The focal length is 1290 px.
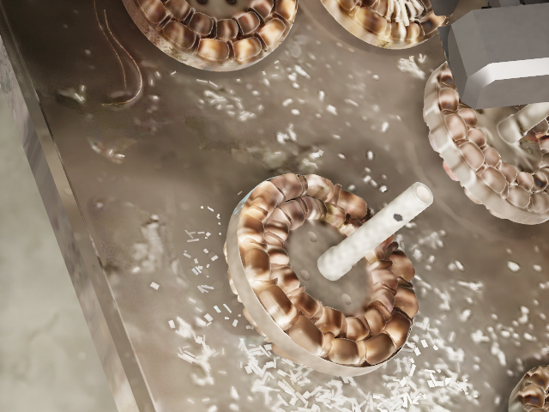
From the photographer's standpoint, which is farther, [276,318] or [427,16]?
[427,16]

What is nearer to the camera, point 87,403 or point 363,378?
point 363,378

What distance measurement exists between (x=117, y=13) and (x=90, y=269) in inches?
8.74

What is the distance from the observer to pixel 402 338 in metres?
0.806

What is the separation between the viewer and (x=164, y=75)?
0.913 meters

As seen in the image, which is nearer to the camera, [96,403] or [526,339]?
[526,339]

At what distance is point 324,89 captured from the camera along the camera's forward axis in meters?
0.962

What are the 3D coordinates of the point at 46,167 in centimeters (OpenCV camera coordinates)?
(-14.9, -2.5, 83.9)

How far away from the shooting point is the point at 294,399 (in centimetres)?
79.7

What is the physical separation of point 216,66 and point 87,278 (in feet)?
0.650

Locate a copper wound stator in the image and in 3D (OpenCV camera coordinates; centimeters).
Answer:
(309, 241), at (2.2, 2.3, 81.4)

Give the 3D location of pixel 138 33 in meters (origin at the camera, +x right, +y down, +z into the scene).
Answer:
(-0.098, -0.125, 0.928)

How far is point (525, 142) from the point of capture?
0.956m

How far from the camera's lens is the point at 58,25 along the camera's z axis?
906mm

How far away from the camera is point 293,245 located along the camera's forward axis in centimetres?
80.3

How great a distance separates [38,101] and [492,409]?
14.36 inches

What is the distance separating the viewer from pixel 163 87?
907 millimetres

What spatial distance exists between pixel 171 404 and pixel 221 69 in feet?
0.877
